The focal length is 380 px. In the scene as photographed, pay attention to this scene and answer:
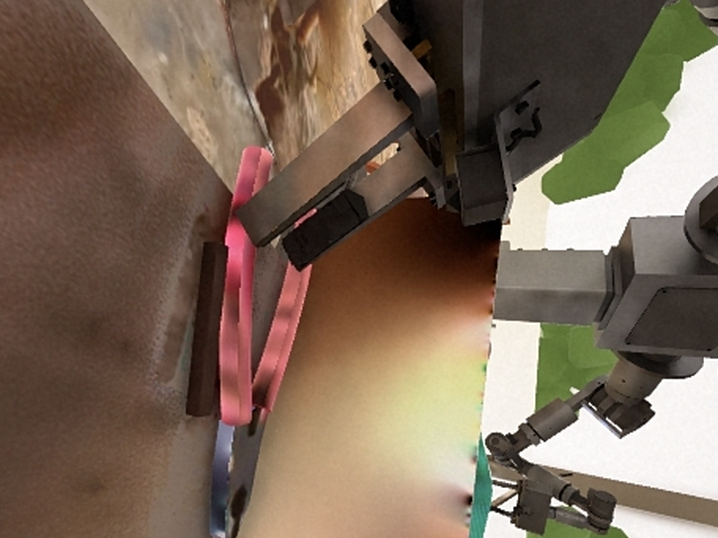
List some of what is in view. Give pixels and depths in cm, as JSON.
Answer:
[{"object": "pink handled pliers", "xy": [235, 461], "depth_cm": 17.8}, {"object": "dark brown bar", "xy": [202, 361], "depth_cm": 16.4}]

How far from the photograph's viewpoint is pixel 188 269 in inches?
6.66

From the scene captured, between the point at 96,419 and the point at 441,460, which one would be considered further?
the point at 441,460

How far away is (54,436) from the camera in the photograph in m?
0.107

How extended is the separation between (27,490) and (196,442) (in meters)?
0.076

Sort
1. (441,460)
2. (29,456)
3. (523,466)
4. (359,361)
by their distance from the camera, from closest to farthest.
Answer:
(29,456)
(441,460)
(359,361)
(523,466)

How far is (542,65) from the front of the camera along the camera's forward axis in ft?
0.531

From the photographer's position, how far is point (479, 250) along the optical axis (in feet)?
0.847

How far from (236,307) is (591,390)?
1477mm

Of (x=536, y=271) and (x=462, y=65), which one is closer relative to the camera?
(x=462, y=65)

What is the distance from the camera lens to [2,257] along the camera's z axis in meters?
0.100

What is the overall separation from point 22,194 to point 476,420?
0.692ft

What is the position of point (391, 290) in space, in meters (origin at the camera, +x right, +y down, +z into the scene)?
(0.018, 0.019, 0.257)

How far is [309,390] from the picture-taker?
22.9 cm

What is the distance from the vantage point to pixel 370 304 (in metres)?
0.255

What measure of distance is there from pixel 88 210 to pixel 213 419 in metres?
0.114

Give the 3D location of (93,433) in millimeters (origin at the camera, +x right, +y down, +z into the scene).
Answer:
(-98, 61, 120)

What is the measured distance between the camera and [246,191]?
7.63 inches
